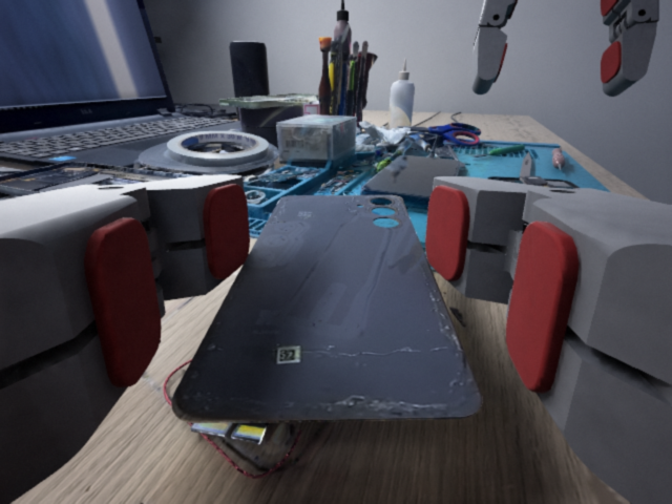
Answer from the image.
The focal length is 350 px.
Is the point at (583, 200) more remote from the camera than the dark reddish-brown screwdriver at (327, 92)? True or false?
false
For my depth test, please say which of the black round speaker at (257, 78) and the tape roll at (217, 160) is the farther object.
Of the pair the black round speaker at (257, 78) and the tape roll at (217, 160), the one farther out is the black round speaker.
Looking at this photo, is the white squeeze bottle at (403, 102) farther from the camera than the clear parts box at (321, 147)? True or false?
true
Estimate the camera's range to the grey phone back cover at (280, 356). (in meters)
Relative to the camera, the grey phone back cover at (280, 356) sits at a depth of 0.095 meters.
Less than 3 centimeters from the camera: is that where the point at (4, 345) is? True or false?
false
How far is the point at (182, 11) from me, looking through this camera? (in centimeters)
Relative to the camera, the point at (182, 11) sits at a depth of 119.6 centimeters.
